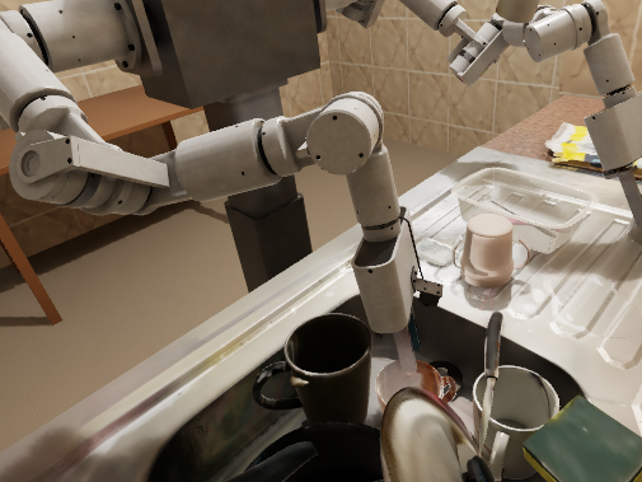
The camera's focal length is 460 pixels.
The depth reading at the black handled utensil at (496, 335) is 59.2 cm.
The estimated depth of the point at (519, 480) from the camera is 54.4 cm.
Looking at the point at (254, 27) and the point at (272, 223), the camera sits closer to the point at (254, 27).
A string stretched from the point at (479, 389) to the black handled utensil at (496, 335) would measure 7.8 cm.
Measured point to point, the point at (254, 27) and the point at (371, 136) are 52.7 cm apart.
